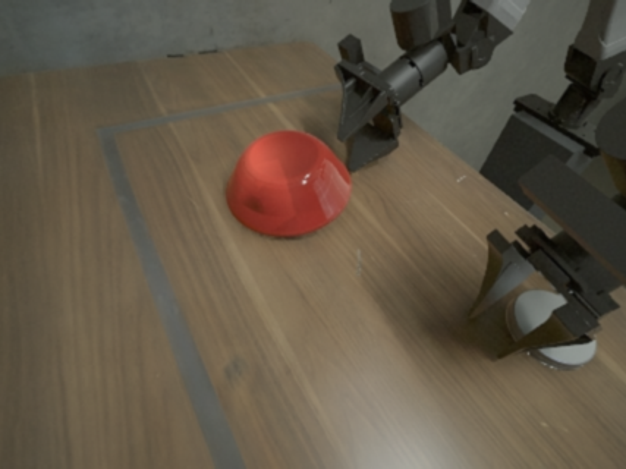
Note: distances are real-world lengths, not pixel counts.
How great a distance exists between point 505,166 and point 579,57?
0.730 ft

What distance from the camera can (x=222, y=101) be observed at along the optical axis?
1.968 ft

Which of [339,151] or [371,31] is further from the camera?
[371,31]

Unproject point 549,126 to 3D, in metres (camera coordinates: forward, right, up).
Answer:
(0.648, 0.462, 0.211)

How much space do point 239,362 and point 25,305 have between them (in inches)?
8.31

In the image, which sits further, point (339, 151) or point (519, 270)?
point (339, 151)

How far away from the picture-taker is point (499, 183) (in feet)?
2.438

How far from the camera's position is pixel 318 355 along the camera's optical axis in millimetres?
318

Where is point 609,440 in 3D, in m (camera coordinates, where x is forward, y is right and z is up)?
(0.287, 0.259, -0.180)

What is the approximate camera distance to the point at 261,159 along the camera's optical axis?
0.402m

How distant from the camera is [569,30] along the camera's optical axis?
1.289 metres

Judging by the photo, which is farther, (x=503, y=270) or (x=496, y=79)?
(x=496, y=79)

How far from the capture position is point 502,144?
70.6 cm

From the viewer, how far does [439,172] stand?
51.9 cm

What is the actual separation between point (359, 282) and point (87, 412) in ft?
0.874

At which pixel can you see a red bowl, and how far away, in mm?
(282, 175), 384 mm

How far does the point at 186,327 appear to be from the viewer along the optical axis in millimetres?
327

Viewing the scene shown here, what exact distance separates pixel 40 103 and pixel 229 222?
40.0 centimetres
